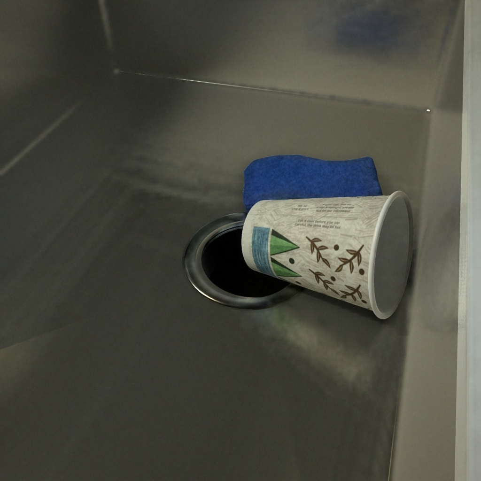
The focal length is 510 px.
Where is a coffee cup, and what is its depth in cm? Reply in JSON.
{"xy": [304, 240], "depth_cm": 36.6}
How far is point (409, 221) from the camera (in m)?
0.392
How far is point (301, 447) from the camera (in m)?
0.313
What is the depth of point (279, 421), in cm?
32.7
